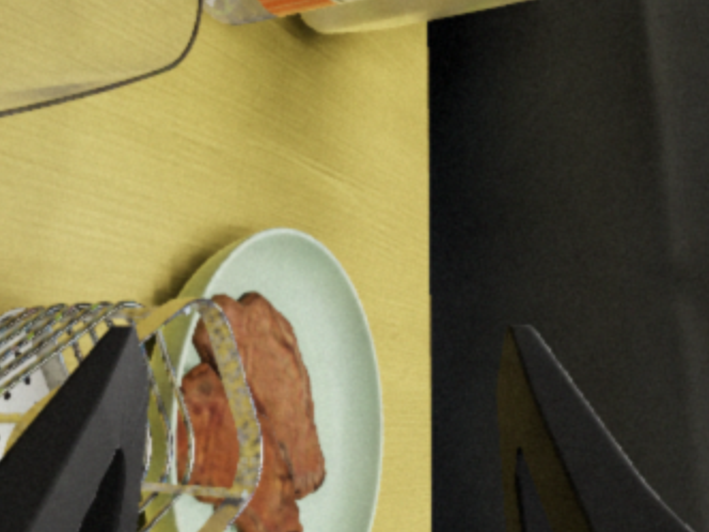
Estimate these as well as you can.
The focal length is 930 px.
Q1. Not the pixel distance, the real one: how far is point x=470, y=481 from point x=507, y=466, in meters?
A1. 0.712 m

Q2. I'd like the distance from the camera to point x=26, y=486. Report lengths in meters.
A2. 0.090 m

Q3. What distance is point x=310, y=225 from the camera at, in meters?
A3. 0.581 m

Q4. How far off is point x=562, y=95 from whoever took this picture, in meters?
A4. 0.801 m

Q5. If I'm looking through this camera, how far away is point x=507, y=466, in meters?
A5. 0.121 m

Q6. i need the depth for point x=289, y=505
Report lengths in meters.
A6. 0.501 m

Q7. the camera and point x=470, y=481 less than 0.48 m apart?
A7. no

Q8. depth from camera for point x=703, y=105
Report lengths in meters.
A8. 0.761 m

